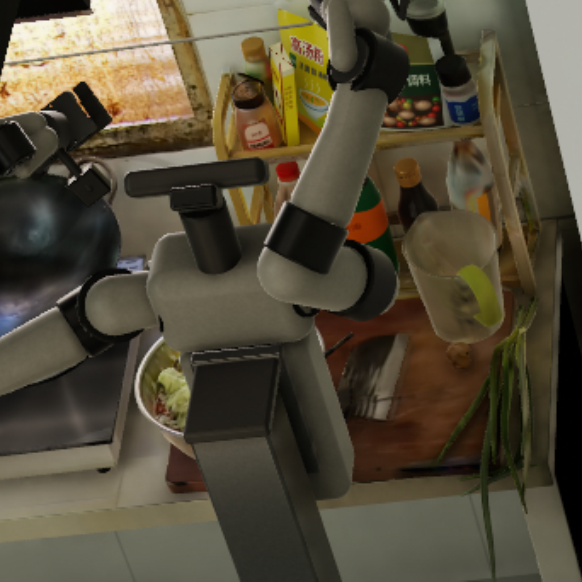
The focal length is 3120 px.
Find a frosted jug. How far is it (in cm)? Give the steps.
Position in the image: (445, 251)
Opposite edges: (413, 280), (500, 273)
Apparent size = sqrt((500 - 413)^2 + (280 - 273)^2) = 87 px
Actual size ≈ 12.5 cm
Distance = focal length * actual size / apparent size = 3120 * 12.5 / 87 = 448.3 cm
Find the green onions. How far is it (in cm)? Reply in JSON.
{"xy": [506, 472], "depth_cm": 430.9}
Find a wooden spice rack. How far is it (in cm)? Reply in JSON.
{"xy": [513, 257], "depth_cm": 464.6}
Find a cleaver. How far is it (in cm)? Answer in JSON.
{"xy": [378, 368], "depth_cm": 449.3}
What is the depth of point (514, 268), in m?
4.627
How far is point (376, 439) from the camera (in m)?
4.384
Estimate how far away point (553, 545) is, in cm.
454.0
